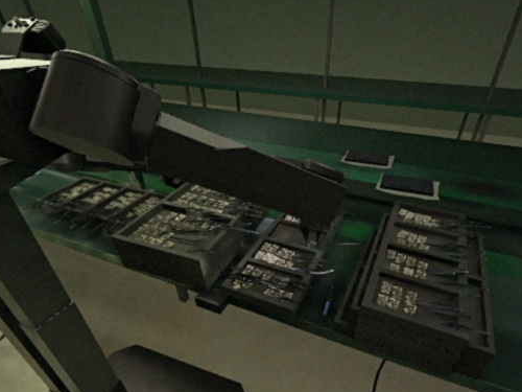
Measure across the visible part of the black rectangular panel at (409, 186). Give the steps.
Real size ≈ 26.7 cm
Edge pixels: (379, 181), (438, 191)
Size in the image = √((438 - 379)² + (191 - 181)²) = 60 px
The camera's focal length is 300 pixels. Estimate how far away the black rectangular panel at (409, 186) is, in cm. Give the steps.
Depth = focal length × real size / size in the image = 300 × 26.7 / 60 = 133.5 cm
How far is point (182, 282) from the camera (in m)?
0.883
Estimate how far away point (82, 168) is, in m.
0.927
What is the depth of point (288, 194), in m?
0.510
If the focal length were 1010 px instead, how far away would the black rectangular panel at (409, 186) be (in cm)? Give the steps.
Depth = focal length × real size / size in the image = 1010 × 26.7 / 60 = 449.4 cm
